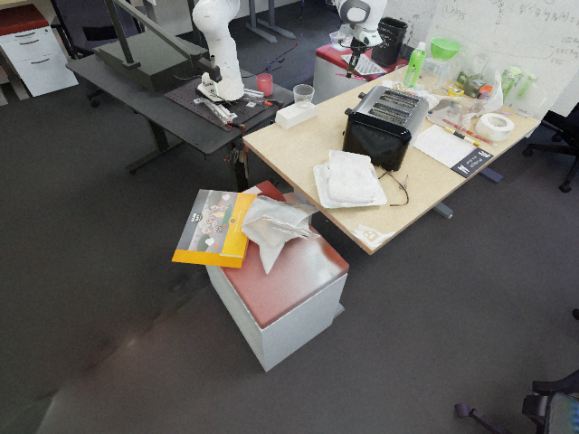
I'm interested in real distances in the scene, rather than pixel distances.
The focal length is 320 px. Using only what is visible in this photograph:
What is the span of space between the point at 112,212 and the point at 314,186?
1501 mm

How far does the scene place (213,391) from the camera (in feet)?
4.608

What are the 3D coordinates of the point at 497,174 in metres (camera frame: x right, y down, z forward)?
(1.498, -0.310, 2.309)

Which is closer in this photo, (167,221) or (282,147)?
(282,147)

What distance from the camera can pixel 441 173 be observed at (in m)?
1.244

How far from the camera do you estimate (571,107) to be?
1.657 metres

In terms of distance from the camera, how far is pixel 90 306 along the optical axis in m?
1.640

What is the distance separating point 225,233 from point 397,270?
1.078m

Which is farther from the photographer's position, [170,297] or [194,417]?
[170,297]

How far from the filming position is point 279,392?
1408 millimetres

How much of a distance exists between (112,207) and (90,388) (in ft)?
3.568

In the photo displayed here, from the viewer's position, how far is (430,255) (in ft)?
6.201

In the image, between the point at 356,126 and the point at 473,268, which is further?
the point at 473,268

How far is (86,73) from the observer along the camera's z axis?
5.631ft

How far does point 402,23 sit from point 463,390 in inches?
84.03

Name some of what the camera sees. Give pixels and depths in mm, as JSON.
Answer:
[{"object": "red cup", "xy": [268, 90], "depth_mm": 1578}, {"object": "white bag", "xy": [272, 227], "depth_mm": 1064}, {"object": "notepad", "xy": [469, 161], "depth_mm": 1284}]

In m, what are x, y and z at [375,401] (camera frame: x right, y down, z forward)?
(0.376, 0.806, 1.394)

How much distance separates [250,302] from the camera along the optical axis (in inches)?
42.25
